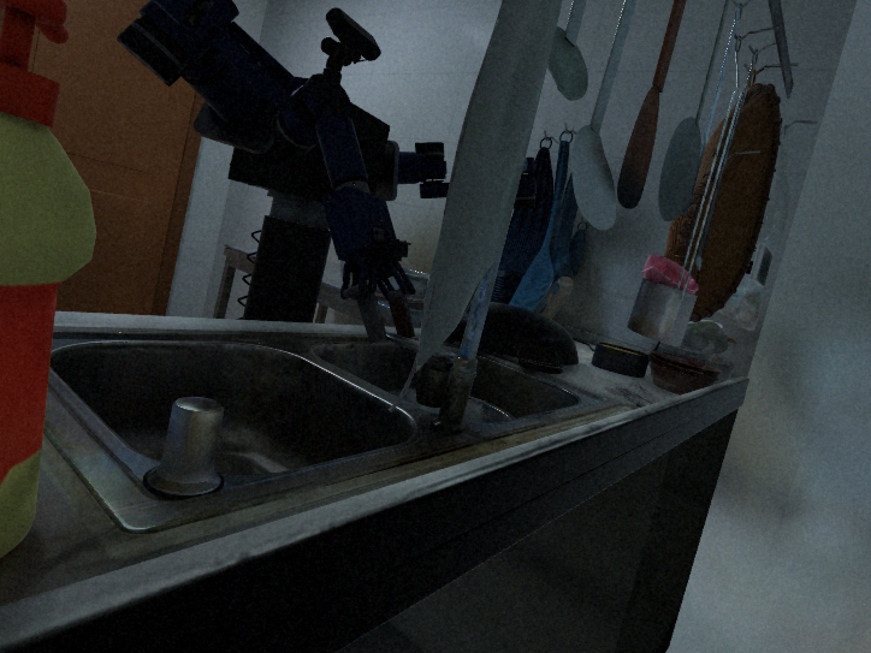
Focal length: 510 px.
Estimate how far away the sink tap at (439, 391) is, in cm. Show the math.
Real size ≈ 6.4 cm
Endpoints: (415, 386), (468, 397)
Apparent size = sqrt((468 - 415)^2 + (397 - 386)^2) = 54 px
Depth = focal length * real size / apparent size = 510 * 6.4 / 54 = 60.4 cm
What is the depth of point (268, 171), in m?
1.091
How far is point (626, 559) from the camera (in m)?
0.908
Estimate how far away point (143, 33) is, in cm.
76.2
